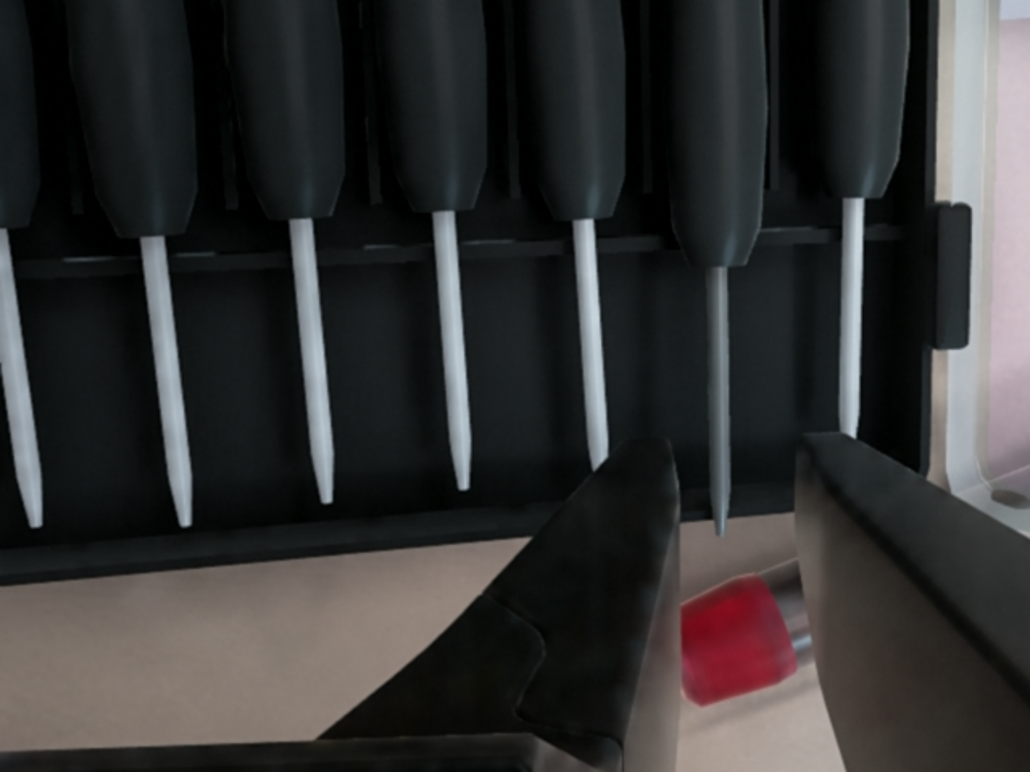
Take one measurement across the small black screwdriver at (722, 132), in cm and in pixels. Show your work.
Actual size ≈ 1.0 cm
Edge pixels: (664, 132), (765, 132)
Apparent size = 765 - 664 = 101 px
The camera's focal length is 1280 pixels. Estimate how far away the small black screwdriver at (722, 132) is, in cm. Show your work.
Depth = focal length × actual size / apparent size = 1280 × 1.0 / 101 = 12.7 cm
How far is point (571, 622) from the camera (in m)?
0.073
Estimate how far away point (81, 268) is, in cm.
12.3
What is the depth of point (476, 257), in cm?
13.1
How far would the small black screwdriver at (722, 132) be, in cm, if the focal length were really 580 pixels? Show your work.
Depth = focal length × actual size / apparent size = 580 × 1.0 / 101 = 5.7 cm
